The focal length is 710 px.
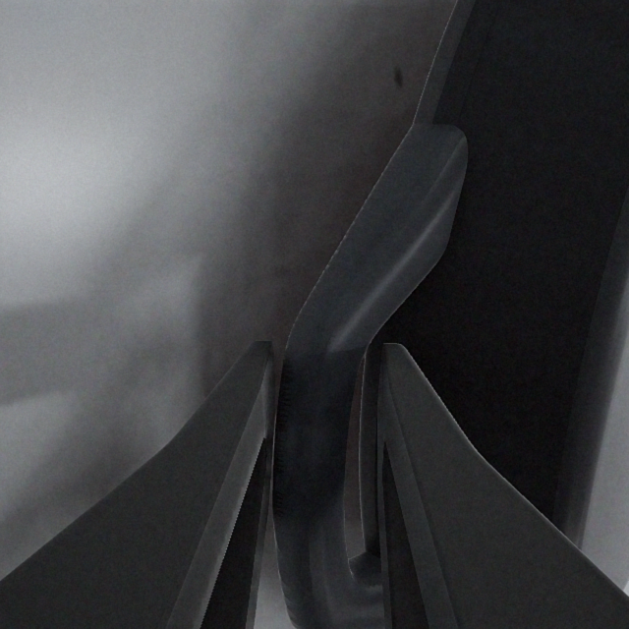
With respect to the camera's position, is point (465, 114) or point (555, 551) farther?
point (465, 114)

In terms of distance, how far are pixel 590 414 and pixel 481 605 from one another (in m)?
0.07

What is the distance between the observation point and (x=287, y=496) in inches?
4.11

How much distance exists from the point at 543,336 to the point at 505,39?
0.153ft

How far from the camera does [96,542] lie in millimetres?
61

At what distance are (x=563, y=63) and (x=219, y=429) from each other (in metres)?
0.08

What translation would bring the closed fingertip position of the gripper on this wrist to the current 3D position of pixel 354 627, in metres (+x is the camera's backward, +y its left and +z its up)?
(-0.014, -0.005, -0.046)

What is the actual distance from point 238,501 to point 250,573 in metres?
0.02

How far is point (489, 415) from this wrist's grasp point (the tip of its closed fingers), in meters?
0.03

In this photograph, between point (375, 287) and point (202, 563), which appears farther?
point (375, 287)

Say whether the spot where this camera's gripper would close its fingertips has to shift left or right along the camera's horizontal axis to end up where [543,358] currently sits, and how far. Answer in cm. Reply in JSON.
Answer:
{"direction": "right", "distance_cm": 3.4}

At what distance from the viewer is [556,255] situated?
0.11 m

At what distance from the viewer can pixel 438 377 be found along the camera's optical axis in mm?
117

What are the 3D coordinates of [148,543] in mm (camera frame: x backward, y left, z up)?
(-61, 14, -19)

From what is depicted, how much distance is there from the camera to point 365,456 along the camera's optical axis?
0.413 ft

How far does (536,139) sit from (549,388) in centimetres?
3.9

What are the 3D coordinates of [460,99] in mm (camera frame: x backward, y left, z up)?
(-111, -23, 33)

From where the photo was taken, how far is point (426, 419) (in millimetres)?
83

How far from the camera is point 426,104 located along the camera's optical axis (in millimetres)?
113

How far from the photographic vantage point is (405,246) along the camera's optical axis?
0.10 m

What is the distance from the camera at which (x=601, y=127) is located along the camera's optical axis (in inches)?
4.27

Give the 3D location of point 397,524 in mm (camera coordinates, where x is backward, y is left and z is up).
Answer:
(-98, -11, -29)

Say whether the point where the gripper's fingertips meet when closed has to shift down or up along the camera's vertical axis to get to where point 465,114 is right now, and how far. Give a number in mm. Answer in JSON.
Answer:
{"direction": "up", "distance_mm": 40}

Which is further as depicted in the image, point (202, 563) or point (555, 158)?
point (555, 158)

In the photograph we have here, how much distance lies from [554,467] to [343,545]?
0.04 metres
